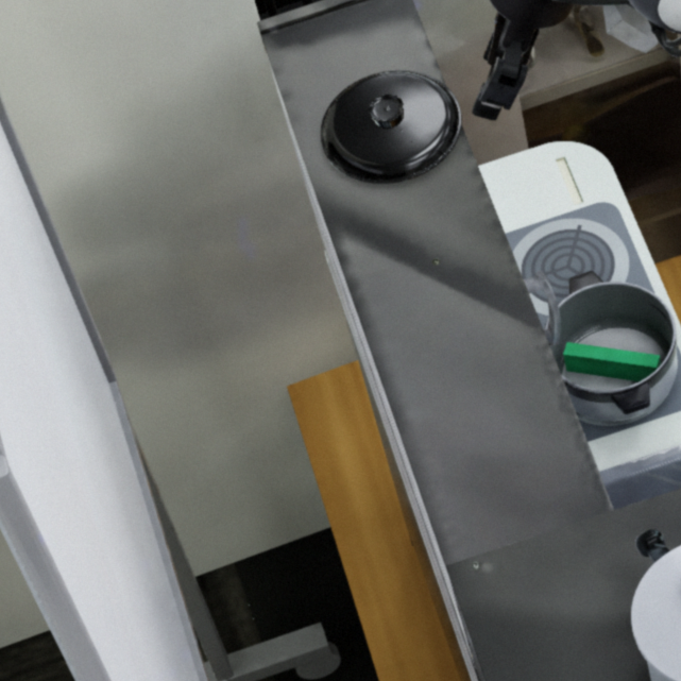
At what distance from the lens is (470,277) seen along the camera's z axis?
255.5 cm

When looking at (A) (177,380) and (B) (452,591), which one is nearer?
(B) (452,591)

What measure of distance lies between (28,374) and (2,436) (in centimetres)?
35.2

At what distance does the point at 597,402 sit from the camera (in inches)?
112.27

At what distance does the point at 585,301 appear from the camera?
2.92m

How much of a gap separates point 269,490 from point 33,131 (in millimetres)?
776

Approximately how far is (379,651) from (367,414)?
31.4cm

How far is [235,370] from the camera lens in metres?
3.57

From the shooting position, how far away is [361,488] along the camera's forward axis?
3529mm

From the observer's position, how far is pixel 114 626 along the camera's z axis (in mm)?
2156

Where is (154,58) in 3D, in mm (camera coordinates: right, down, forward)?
(-190, -287, 3129)

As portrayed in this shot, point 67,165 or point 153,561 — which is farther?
point 67,165

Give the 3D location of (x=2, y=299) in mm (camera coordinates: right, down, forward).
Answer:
(-238, -29, 2165)

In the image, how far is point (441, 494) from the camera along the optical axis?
244.0 centimetres

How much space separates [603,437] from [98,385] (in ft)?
1.62

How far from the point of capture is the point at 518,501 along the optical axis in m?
2.42
